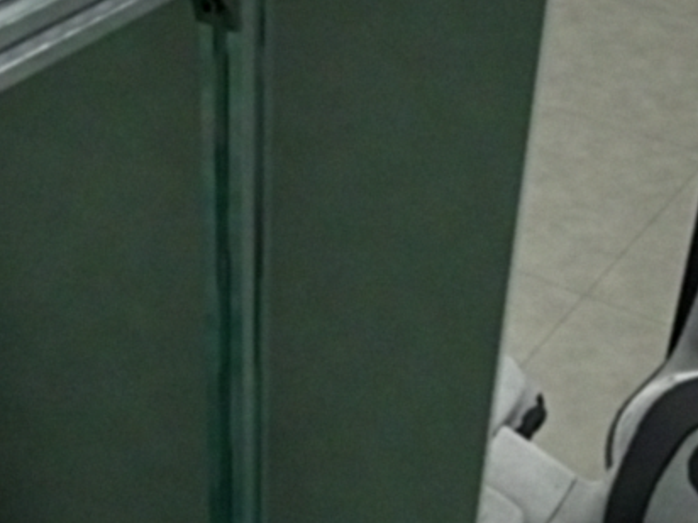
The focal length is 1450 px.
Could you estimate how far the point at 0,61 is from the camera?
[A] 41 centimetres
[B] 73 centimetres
A
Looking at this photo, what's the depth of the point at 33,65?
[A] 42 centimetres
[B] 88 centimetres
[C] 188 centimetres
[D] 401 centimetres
A
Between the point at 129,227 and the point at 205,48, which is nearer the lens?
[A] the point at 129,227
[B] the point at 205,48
B
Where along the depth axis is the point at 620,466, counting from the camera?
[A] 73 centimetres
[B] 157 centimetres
A
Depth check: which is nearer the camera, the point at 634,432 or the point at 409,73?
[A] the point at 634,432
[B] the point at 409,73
B
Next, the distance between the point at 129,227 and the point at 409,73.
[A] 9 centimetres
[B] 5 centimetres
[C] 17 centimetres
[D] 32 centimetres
C
